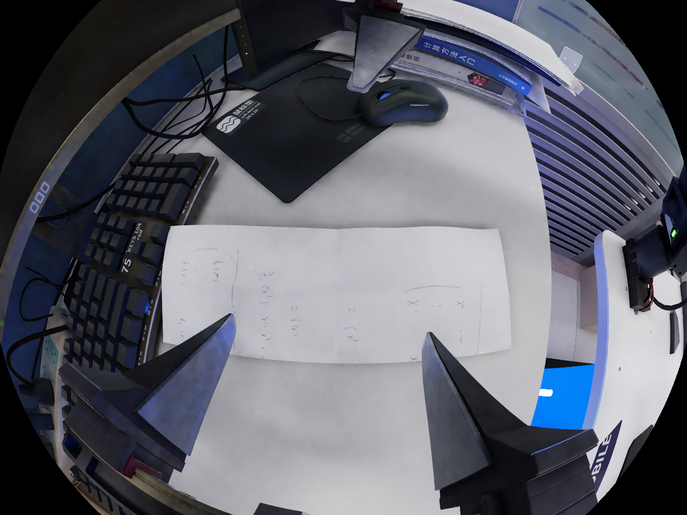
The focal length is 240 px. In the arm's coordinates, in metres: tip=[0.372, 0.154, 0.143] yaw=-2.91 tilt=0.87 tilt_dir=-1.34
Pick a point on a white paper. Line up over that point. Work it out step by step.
White paper: at (376, 298)
Going straight down, the gripper lands at: (334, 340)
Error right in the image ~ 0.029 m
Error up in the image ~ 0.034 m
Image right, in the arm's axes = (cos(yaw), sin(yaw)) = (cos(-2.91), sin(-2.91)) = (-0.973, -0.230)
Image up, in the arm's axes = (-sin(yaw), cos(yaw)) = (0.230, -0.973)
Move = error right * image right + error up * image up = 0.029 * (-0.973, -0.230) + 0.034 * (0.230, -0.973) = (-0.020, -0.040) m
New position = tip + move = (0.372, 0.154) + (-0.020, -0.040) = (0.352, 0.114) m
Distance to move = sqrt((-0.020)**2 + (-0.040)**2) = 0.045 m
Lined up already (within 0.02 m)? 0.045 >= 0.02, so no
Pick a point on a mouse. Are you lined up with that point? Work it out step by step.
Mouse: at (409, 96)
Going straight down, the gripper lands at: (334, 340)
Error right in the image ~ 0.060 m
Error up in the image ~ 0.254 m
Image right, in the arm's axes = (cos(yaw), sin(yaw)) = (cos(-2.91), sin(-2.91)) = (-0.973, -0.230)
Image up, in the arm's axes = (-sin(yaw), cos(yaw)) = (0.230, -0.973)
Move = error right * image right + error up * image up = 0.060 * (-0.973, -0.230) + 0.254 * (0.230, -0.973) = (0.000, -0.261) m
New position = tip + move = (0.372, 0.154) + (0.000, -0.261) = (0.372, -0.107) m
Distance to move = sqrt(0.000**2 + (-0.261)**2) = 0.261 m
Lined up (within 0.02 m)? 0.261 >= 0.02, so no
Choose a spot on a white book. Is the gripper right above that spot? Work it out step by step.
White book: at (410, 53)
Going straight down, the gripper lands at: (334, 340)
Error right in the image ~ 0.076 m
Error up in the image ~ 0.393 m
Image right, in the arm's axes = (cos(yaw), sin(yaw)) = (cos(-2.91), sin(-2.91)) = (-0.973, -0.230)
Image up, in the arm's axes = (-sin(yaw), cos(yaw)) = (0.230, -0.973)
Move = error right * image right + error up * image up = 0.076 * (-0.973, -0.230) + 0.393 * (0.230, -0.973) = (0.016, -0.400) m
New position = tip + move = (0.372, 0.154) + (0.016, -0.400) = (0.388, -0.246) m
Distance to move = sqrt(0.016**2 + (-0.400)**2) = 0.400 m
Lined up (within 0.02 m)? 0.400 >= 0.02, so no
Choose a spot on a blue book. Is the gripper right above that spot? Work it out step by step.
Blue book: at (451, 51)
Going straight down, the gripper lands at: (334, 340)
Error right in the image ~ 0.132 m
Error up in the image ~ 0.377 m
Image right, in the arm's axes = (cos(yaw), sin(yaw)) = (cos(-2.91), sin(-2.91)) = (-0.973, -0.230)
Image up, in the arm's axes = (-sin(yaw), cos(yaw)) = (0.230, -0.973)
Move = error right * image right + error up * image up = 0.132 * (-0.973, -0.230) + 0.377 * (0.230, -0.973) = (-0.042, -0.397) m
New position = tip + move = (0.372, 0.154) + (-0.042, -0.397) = (0.330, -0.243) m
Distance to move = sqrt((-0.042)**2 + (-0.397)**2) = 0.399 m
Lined up (within 0.02 m)? 0.399 >= 0.02, so no
